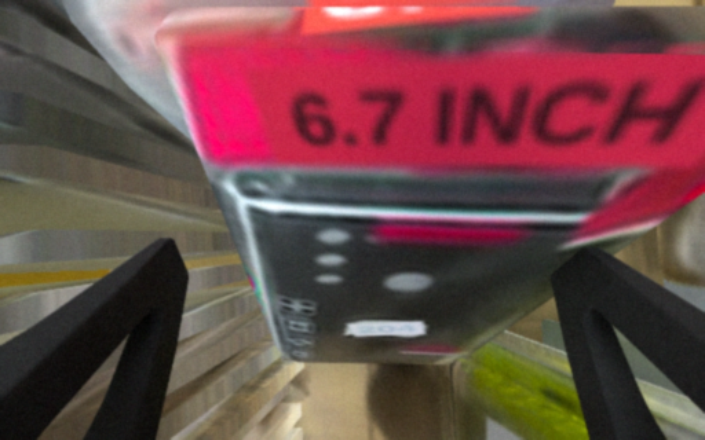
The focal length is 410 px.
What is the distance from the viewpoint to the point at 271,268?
0.121 m

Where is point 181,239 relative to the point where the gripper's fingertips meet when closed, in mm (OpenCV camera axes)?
(-59, -2, 35)

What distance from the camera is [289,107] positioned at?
65 millimetres

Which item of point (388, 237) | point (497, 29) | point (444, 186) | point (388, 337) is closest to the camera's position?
point (497, 29)

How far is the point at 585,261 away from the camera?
8.4cm

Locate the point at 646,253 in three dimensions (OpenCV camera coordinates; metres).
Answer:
(0.146, 0.017, 0.201)

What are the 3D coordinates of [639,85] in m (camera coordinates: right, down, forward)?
(0.036, -0.017, 0.051)

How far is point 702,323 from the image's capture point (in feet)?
0.201

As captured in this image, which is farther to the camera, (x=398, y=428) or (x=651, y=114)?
(x=398, y=428)

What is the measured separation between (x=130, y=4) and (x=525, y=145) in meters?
0.064

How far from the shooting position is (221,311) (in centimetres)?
15.8

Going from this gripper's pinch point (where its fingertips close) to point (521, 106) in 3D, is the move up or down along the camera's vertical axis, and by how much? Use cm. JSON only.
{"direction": "up", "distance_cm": 2.4}

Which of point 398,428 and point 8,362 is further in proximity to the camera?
point 398,428

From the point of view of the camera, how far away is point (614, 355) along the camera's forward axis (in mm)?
83

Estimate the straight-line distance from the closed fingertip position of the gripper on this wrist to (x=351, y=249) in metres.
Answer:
0.010

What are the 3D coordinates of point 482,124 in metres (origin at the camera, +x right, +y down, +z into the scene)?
(0.019, -0.014, 0.061)

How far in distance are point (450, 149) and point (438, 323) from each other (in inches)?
3.76

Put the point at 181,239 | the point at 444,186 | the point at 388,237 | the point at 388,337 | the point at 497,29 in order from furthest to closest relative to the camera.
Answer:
the point at 388,337
the point at 181,239
the point at 388,237
the point at 444,186
the point at 497,29

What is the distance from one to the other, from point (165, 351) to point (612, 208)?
0.304 feet

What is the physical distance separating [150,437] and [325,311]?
72 mm

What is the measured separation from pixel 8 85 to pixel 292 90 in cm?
8.7

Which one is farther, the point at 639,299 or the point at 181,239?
the point at 181,239

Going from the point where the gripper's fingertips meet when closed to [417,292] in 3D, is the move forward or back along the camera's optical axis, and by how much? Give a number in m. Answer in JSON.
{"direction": "forward", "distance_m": 0.025}

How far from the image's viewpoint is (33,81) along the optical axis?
3.96 inches

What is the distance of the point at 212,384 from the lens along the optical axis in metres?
0.149

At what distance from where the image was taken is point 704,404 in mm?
58

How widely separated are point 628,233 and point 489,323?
70 millimetres
